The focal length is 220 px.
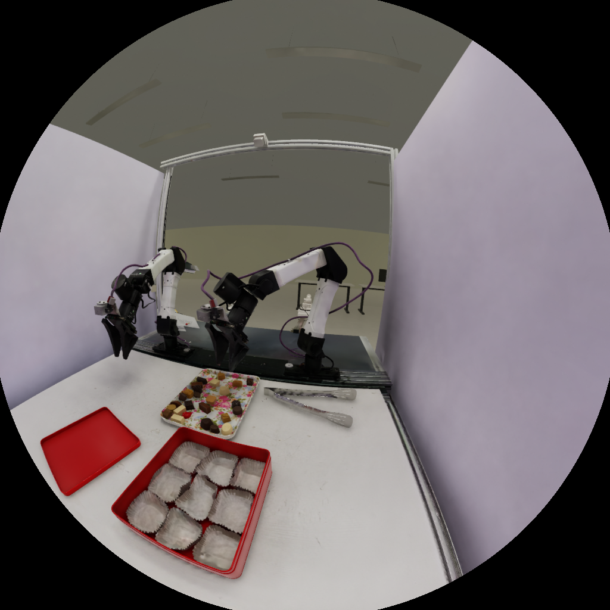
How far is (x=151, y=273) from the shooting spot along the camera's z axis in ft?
1.942

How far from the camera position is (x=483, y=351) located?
27.6 centimetres

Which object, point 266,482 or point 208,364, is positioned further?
point 208,364

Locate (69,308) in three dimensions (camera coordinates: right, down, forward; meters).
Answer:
(-0.906, 0.015, 0.475)

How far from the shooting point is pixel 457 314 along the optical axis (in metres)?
0.374

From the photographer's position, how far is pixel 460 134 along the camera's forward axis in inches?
11.02

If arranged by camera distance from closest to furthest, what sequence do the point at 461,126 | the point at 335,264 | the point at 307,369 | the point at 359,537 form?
the point at 359,537, the point at 461,126, the point at 335,264, the point at 307,369

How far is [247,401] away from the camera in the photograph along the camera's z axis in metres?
0.561

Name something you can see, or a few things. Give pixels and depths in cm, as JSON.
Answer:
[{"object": "red box lid", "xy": [108, 441], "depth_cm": 27.7}, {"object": "paper cup", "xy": [159, 500], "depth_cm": 19.2}]

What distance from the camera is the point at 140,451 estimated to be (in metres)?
0.294

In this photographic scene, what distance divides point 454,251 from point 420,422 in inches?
16.91

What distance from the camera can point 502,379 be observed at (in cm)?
21.6

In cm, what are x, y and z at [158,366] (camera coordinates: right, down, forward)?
(-56.2, 23.4, 67.2)

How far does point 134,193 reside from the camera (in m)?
0.739

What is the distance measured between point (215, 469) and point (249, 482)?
0.074 meters

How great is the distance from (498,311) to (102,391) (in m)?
1.004

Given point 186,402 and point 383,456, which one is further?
point 186,402

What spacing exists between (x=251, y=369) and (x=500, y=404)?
74.8cm
